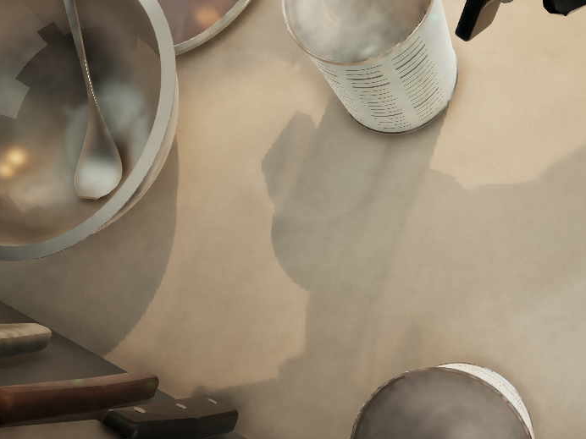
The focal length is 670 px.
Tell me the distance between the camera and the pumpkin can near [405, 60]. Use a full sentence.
Relative to the camera, the pumpkin can near [405, 60] sits at a depth of 32.2 cm.
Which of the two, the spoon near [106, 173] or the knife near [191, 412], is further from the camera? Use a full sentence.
Of the spoon near [106, 173] and the knife near [191, 412], the one farther from the camera is the spoon.
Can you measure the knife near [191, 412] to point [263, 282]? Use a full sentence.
The real-world distance between the knife near [191, 412] and point [263, 282] is approximately 10.3 cm.
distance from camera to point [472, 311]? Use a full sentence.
In this image, the depth of point [472, 311] is roughly 38.1 cm.
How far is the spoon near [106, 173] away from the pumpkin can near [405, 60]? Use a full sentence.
Between the spoon near [106, 173] and the pumpkin can near [405, 60], the distance is 24.2 cm.
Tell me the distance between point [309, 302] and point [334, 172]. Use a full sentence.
A string stretched from point [309, 302] to point [334, 172] would measure 8.4 cm.
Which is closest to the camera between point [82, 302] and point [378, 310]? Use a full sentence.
Of point [378, 310] and point [82, 302], the one nearer the lens is point [378, 310].
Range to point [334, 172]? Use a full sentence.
The z-distance from the camera to point [334, 172] is 42.4 cm.
